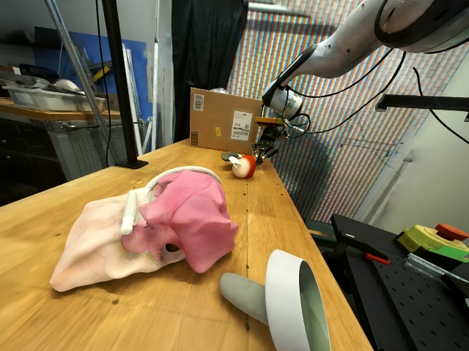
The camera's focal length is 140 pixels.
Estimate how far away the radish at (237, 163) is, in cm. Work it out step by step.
Physical size ≈ 8.2 cm
Endpoints: (234, 176), (240, 155)
Size in pixels = √((240 − 234)² + (176 − 155)²) = 22 px
Distance from the camera = focal length × physical size / size in pixels = 140 × 8.2 / 22 = 52.2 cm
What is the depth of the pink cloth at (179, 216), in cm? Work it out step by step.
Physical size ≈ 13.0 cm
Endpoints: (141, 205), (235, 233)
Size in pixels = √((235 − 141)² + (233 − 205)²) = 98 px
Distance from the camera = focal length × physical size / size in pixels = 140 × 13.0 / 98 = 18.6 cm
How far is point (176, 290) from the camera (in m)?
0.176
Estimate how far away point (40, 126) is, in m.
0.749
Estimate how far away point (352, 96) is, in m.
1.063
